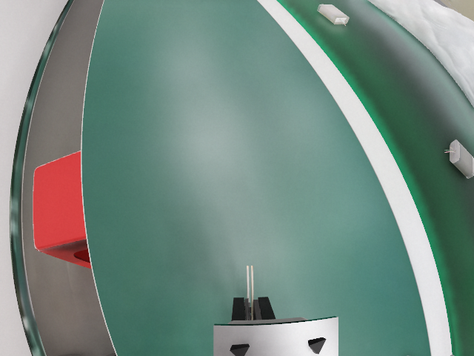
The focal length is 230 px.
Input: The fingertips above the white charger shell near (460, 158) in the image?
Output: No
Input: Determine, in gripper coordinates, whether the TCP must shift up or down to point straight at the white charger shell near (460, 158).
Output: Up
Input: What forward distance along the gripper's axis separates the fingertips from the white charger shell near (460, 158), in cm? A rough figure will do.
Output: 10 centimetres
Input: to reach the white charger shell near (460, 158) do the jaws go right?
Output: Yes
